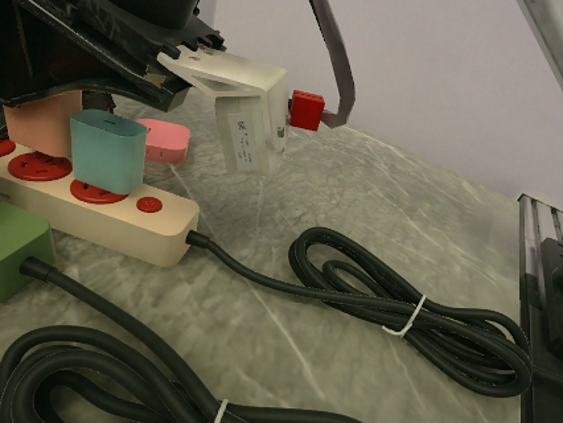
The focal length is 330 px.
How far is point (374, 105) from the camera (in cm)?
65.7
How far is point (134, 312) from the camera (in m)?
0.19
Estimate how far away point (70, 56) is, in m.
0.17
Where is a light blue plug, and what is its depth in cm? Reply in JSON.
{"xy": [102, 132], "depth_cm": 20.2}
